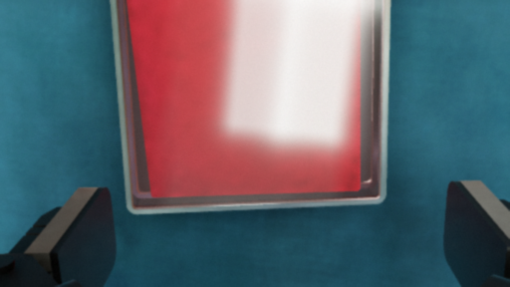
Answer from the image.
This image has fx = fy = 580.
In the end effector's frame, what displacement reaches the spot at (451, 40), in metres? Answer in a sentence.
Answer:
The gripper should go 0.052 metres to the right, 0.040 metres up and 0.035 metres forward.
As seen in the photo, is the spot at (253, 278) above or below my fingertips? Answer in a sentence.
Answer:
In the photo, the spot at (253, 278) is below the fingertips.
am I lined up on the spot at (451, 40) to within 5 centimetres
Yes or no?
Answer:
No.
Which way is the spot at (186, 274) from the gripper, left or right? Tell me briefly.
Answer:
The spot at (186, 274) is positioned to the gripper's left.
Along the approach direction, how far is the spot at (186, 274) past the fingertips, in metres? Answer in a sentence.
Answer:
Measured along the approach axis, the fingertips are short of the spot at (186, 274) by 0.034 metres.
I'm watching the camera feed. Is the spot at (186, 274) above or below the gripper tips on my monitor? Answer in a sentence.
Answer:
The spot at (186, 274) appears below the gripper tips in the photo.
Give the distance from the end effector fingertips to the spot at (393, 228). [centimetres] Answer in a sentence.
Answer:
The distance from the fingertips to the spot at (393, 228) is 5.7 centimetres.
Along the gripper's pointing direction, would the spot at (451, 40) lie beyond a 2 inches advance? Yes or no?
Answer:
No.
